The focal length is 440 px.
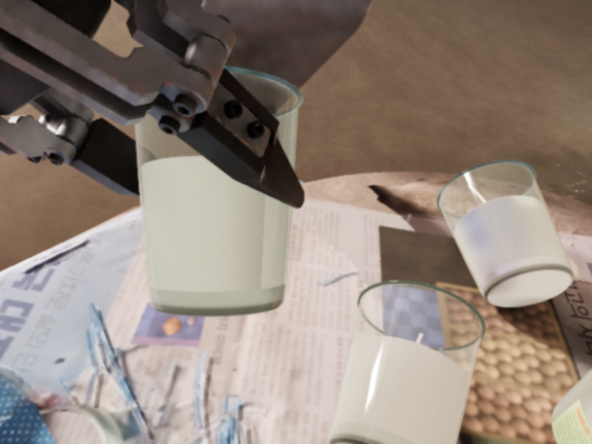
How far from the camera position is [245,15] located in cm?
40.7

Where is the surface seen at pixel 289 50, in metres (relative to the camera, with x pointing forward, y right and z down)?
(0.493, -0.008, -0.191)

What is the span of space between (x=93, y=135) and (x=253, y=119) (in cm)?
7.7

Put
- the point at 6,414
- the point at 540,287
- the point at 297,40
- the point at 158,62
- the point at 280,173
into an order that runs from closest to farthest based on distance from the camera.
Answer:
the point at 158,62
the point at 280,173
the point at 6,414
the point at 540,287
the point at 297,40

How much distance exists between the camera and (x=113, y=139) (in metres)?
0.17

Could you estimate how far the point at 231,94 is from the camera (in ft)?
0.41

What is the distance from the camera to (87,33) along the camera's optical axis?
0.11 m

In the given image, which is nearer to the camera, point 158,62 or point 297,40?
point 158,62

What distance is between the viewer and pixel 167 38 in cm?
11.5

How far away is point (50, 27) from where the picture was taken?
0.279 ft

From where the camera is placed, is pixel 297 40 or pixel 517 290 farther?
pixel 297 40

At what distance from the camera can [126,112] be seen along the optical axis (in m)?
0.10

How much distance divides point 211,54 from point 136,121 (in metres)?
0.03

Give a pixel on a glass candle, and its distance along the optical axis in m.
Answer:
[422, 331], 0.221 m

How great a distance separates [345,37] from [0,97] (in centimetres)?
40.5

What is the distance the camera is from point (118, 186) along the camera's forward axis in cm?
18.0

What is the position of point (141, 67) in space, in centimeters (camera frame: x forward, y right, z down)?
(9.5, -3.5, -3.4)

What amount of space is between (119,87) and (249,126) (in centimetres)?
4.3
